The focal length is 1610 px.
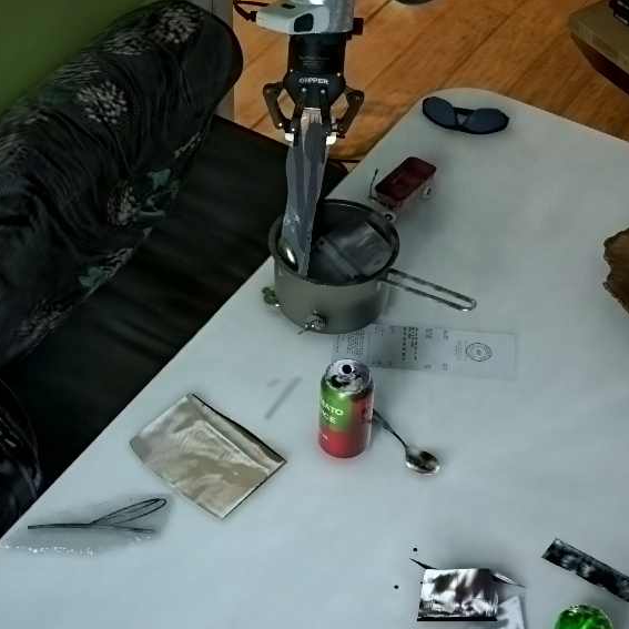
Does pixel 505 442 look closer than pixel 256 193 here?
Yes

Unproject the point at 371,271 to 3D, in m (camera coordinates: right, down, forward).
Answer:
(0.075, -0.057, 2.143)

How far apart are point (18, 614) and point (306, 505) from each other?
1.206ft

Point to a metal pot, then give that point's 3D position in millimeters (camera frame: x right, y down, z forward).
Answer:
(336, 305), at (29, -12, 2110)

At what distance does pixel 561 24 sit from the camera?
12.890 ft

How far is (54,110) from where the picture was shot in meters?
2.494

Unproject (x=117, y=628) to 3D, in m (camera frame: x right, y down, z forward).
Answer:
(-0.223, 0.354, 1.813)

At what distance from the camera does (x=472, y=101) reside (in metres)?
2.539

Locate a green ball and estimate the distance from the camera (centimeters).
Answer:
[580,624], 177.7 centimeters

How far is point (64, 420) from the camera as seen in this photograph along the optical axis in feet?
7.588

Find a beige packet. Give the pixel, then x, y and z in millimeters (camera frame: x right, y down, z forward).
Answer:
(215, 444), at (-123, 161, 1998)

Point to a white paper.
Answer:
(486, 354)

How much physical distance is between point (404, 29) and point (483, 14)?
0.683 ft

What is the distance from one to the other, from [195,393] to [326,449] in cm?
19.7

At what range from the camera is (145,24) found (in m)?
2.631

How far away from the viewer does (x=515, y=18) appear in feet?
12.924

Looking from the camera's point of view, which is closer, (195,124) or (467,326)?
(467,326)

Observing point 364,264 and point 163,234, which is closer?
point 364,264

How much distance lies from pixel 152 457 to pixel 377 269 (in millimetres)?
401

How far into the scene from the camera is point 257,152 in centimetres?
276.5

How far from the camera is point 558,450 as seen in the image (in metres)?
2.026
